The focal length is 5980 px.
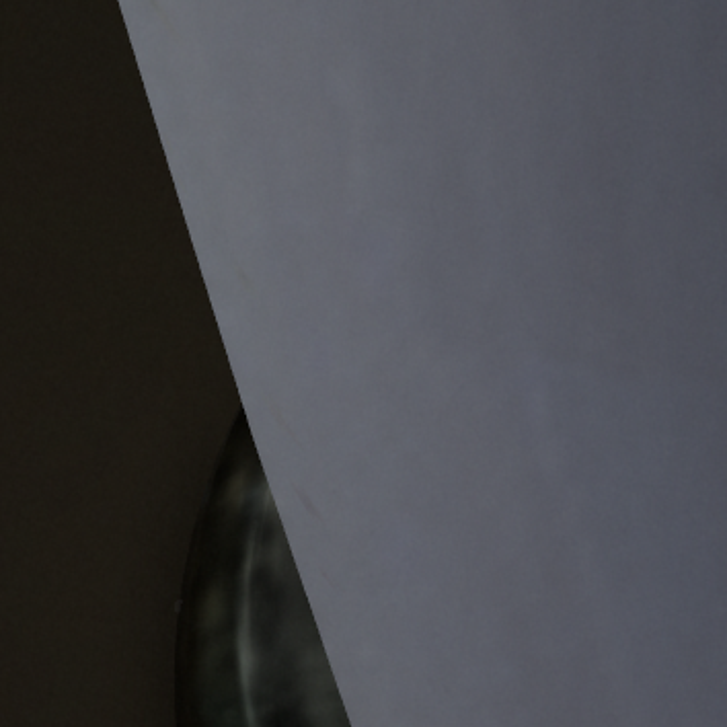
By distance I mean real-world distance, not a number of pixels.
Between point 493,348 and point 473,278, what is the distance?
0.01m

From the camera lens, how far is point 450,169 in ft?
1.58

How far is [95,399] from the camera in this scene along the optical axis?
2.325 feet

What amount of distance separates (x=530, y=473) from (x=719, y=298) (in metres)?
0.04

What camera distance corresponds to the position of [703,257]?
48.1 cm

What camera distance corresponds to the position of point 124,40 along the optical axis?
736mm

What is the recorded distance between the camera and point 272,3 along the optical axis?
1.563 feet

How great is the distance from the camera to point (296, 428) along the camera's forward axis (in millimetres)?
552

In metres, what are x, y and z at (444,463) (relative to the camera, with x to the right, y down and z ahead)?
(0.007, 0.009, 0.528)

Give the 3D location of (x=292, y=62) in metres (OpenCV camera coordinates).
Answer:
(-0.006, -0.024, 0.483)

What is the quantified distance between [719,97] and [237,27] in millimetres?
46

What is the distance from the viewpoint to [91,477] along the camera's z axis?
2.306ft

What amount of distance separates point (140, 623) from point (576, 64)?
0.788 ft

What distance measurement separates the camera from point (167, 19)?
1.643 ft

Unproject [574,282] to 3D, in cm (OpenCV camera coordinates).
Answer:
(1.7, -0.7, 48.9)

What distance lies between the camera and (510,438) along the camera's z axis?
0.52m

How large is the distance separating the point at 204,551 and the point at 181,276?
5.0 cm

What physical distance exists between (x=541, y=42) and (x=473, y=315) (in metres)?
0.05
